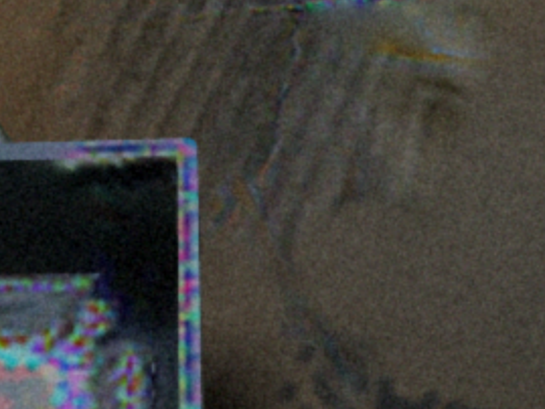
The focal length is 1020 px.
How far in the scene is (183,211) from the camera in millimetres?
122

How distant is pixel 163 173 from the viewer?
0.13 meters

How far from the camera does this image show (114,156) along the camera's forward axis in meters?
0.12

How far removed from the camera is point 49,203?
0.13 meters

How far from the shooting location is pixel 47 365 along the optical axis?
13.9 cm

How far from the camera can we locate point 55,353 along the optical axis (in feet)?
0.46
